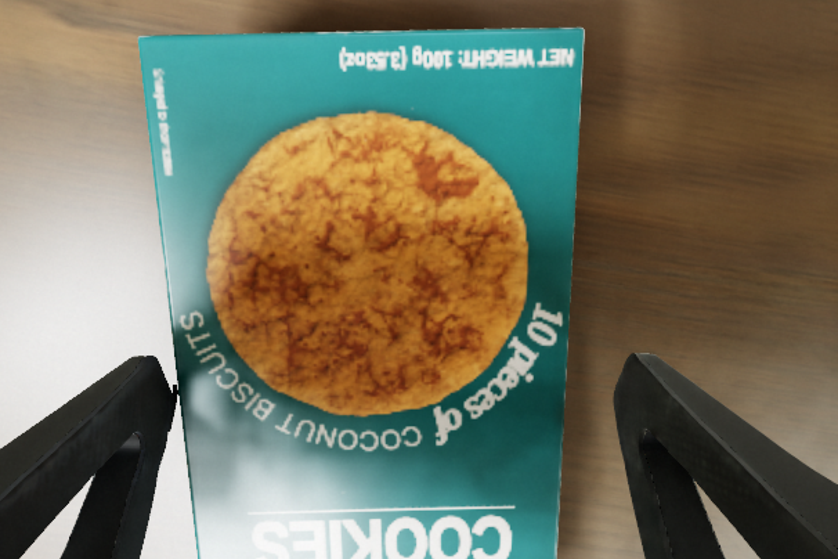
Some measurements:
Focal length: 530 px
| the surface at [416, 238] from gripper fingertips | 2.7 cm. |
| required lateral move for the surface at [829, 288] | Right. |
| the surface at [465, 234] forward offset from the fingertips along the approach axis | 1.1 cm. |
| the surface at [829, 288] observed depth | 14.4 cm. |
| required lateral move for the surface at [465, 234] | Right. |
